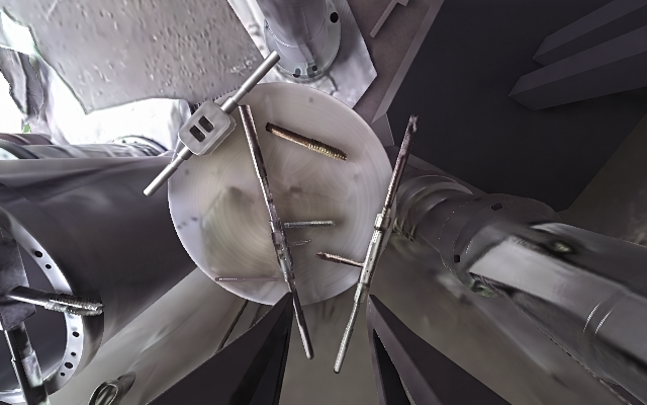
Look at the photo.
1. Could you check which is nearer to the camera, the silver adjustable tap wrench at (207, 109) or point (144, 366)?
Of the two, the silver adjustable tap wrench at (207, 109) and point (144, 366), the one nearest the camera is the silver adjustable tap wrench at (207, 109).
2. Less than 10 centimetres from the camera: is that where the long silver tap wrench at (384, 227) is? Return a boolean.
false
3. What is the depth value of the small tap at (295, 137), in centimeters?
The z-distance from the camera to the small tap at (295, 137) is 17.6 centimetres.
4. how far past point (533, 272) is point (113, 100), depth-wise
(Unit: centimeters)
Seen from the camera, point (113, 100) lies further off than point (533, 272) by about 60.3 centimetres.
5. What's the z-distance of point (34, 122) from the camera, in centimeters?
The camera's distance to point (34, 122) comes out to 77.1 centimetres.
